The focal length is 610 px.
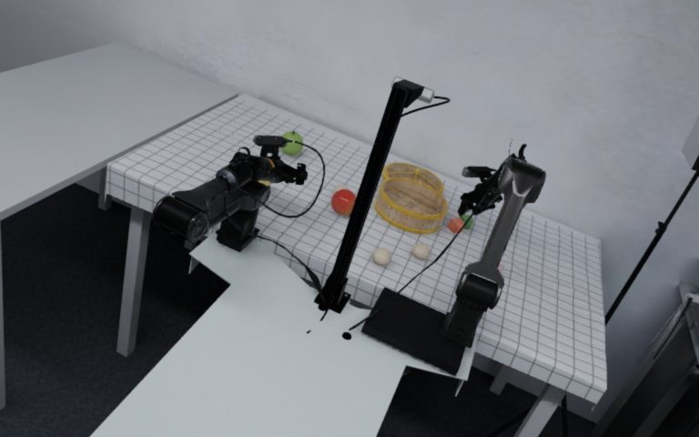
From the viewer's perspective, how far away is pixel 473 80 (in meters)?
2.061

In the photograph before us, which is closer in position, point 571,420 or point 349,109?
point 349,109

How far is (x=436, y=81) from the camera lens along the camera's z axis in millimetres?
2105

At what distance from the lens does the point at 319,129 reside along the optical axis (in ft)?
7.460

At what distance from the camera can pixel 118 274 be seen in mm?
2437

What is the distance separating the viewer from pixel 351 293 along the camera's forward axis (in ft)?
5.241

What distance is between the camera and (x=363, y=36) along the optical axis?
2.125 metres

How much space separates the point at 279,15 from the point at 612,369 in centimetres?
181.5

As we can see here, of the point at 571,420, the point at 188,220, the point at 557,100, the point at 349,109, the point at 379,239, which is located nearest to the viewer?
the point at 188,220

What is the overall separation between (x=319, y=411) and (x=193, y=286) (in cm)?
143.1

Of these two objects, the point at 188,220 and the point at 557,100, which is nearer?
the point at 188,220

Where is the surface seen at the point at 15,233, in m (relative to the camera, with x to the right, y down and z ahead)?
(-1.351, 0.061, 2.473)

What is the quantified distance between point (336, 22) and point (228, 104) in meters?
0.490

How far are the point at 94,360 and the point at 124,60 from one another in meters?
1.118

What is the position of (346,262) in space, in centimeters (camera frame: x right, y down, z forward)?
(-0.7, 10.1, 140.4)

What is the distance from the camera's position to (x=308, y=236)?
1.662 metres

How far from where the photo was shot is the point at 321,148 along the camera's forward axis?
7.029 feet
